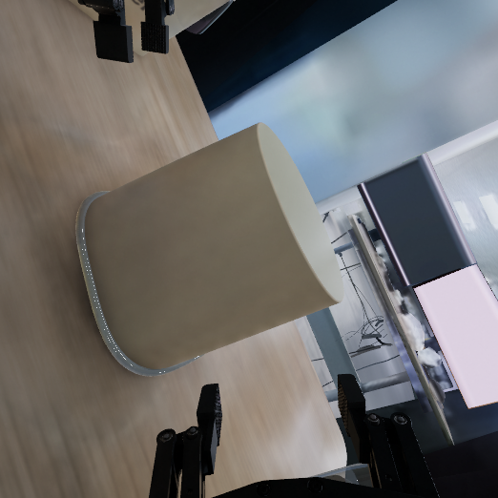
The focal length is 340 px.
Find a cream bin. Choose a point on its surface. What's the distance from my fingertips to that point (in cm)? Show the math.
Where the fingertips would meet: pixel (279, 401), depth ≈ 15.8 cm
Cream bin: pixel (234, 224), depth ≈ 18.0 cm
Forward = object depth - fingertip depth = 18.0 - 15.8 = 2.2 cm
Right of the fingertips ≈ -2.3 cm
Down from the fingertips ≈ -8.3 cm
Distance = sqrt(forward^2 + right^2 + down^2) = sqrt(2.2^2 + (-2.3)^2 + (-8.3)^2) = 8.9 cm
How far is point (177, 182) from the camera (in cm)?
20.0
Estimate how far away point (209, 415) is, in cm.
14.3
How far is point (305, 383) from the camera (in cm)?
47.0
